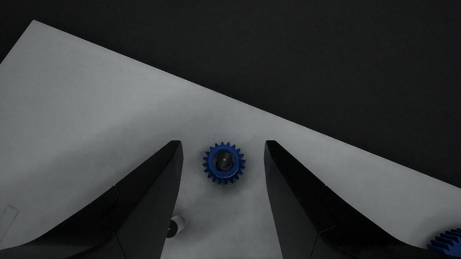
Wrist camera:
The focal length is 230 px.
distance left right from fingers to point <236, 105>, in inches?
Answer: right 0.3 in
Report fingertip-to-point <367, 117> range. Use inches.
Answer: around 3.9 in
How far am I from point <244, 0>, measured at the fingertips, in inches?
Answer: around 4.8 in
From the camera, how far is point <236, 105>, in inches?
Answer: around 5.5 in
